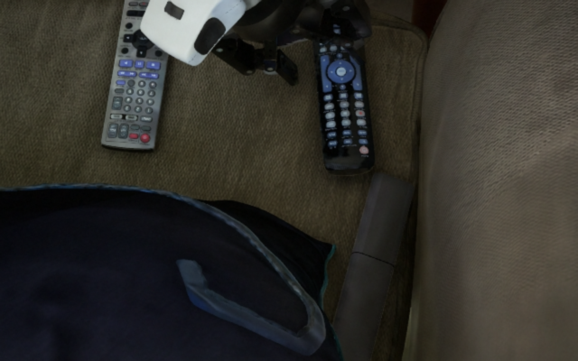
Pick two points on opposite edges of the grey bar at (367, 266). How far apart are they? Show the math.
Actual span ≈ 4.1 cm
Endpoints: (348, 262), (392, 273)
Apparent span = sqrt((392 - 348)^2 + (273 - 262)^2) = 45 px
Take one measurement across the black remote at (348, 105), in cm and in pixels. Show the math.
Actual span ≈ 4.7 cm
Endpoints: (318, 109), (369, 104)
Apparent span = sqrt((369 - 318)^2 + (109 - 104)^2) = 51 px
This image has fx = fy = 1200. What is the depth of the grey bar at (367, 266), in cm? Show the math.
Depth = focal length * actual span / apparent span = 1200 * 4.1 / 45 = 109.3 cm
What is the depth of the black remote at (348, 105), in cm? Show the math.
Depth = focal length * actual span / apparent span = 1200 * 4.7 / 51 = 110.6 cm
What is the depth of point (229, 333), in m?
0.760
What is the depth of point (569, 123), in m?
0.870
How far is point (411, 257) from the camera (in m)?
1.151
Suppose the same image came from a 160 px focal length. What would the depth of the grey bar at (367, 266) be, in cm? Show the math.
Depth = focal length * actual span / apparent span = 160 * 4.1 / 45 = 14.6 cm
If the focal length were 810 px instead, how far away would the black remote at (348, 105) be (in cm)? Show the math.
Depth = focal length * actual span / apparent span = 810 * 4.7 / 51 = 74.6 cm
